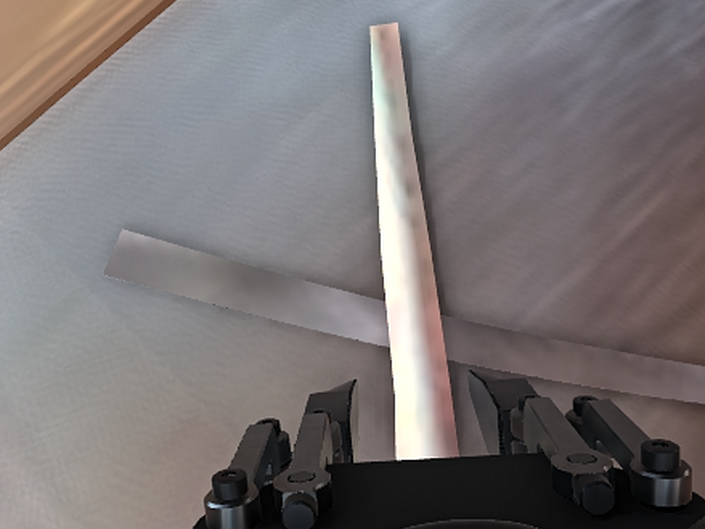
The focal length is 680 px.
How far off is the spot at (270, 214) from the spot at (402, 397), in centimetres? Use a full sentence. The real-world distance between the spot at (402, 397) and the spot at (270, 214) is approximately 9.1 centimetres.
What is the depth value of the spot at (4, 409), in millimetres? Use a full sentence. From the lens, the spot at (4, 409) is about 253 millimetres away.
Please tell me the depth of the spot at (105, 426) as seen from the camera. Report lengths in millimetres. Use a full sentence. The spot at (105, 426) sits 247 millimetres from the camera.
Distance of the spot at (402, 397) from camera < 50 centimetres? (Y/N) Y.
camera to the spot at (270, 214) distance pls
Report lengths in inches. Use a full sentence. The spot at (270, 214) sits 10.8 inches from the camera.
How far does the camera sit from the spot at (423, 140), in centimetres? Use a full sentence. The distance from the camera to the spot at (423, 140) is 28.3 centimetres.
